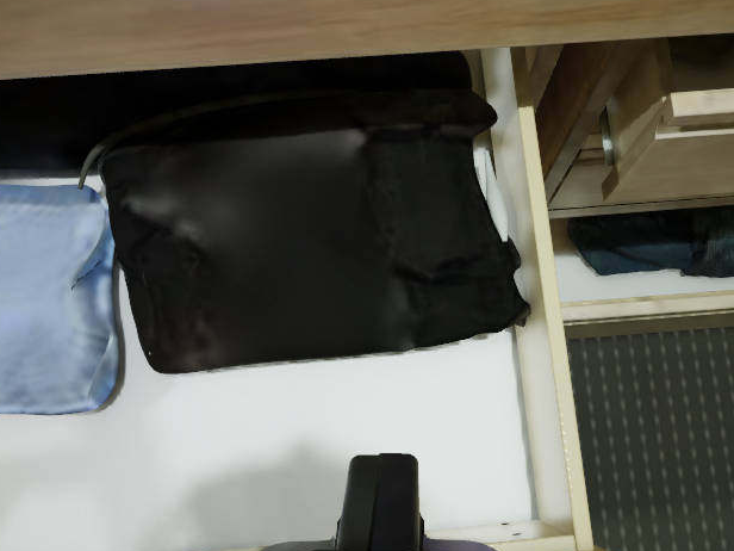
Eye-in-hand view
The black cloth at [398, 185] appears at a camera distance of 66.4 cm.
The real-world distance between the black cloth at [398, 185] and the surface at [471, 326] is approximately 13.1 cm.
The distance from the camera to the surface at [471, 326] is 65.5 cm.
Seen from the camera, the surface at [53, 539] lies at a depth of 69.8 cm.
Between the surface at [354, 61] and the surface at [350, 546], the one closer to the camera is the surface at [350, 546].
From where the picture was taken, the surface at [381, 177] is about 66.1 cm away.
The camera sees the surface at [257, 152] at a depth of 67.3 cm.
